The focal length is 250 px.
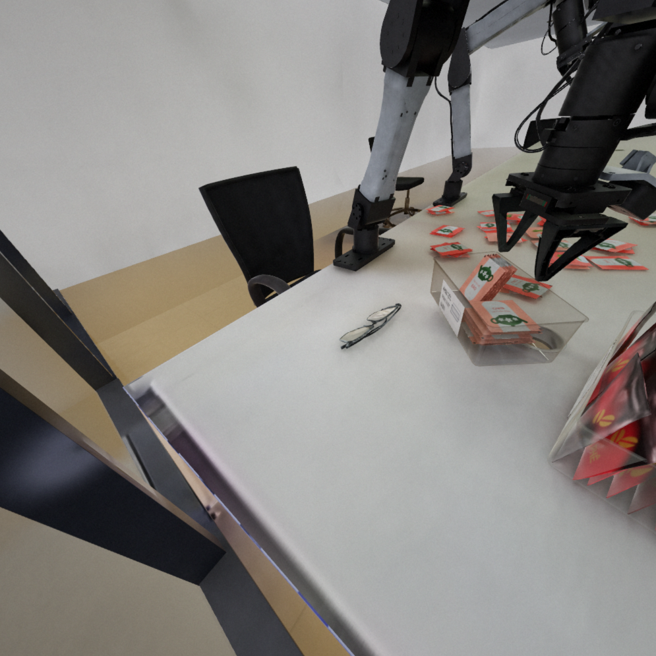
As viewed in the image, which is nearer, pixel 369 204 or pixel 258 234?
pixel 369 204

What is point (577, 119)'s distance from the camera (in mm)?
241

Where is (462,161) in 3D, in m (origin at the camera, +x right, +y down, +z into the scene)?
(0.480, -0.604, 0.901)

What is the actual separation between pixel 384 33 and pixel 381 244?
0.379m

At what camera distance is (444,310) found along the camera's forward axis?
425mm

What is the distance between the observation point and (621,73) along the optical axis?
0.679ft

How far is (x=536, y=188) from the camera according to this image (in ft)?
0.902

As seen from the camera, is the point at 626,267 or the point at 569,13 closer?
the point at 626,267

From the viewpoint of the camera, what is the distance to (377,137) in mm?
455

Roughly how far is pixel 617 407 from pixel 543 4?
108.8 centimetres

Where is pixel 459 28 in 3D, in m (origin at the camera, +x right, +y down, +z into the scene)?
(0.180, -0.415, 0.342)

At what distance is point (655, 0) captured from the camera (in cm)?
17.7

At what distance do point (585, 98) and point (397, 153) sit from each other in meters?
0.279

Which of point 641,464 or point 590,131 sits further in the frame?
point 590,131

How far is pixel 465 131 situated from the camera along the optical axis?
859 mm

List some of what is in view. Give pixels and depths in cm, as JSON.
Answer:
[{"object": "coffee sachet", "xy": [629, 387], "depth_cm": 19.6}, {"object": "red tea packet", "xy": [615, 261], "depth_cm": 52.3}, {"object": "black glasses", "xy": [352, 336], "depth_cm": 38.8}, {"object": "clear plastic container", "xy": [532, 339], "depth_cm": 30.7}]

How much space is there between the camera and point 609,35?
0.216 meters

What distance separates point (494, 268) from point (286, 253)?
0.925 m
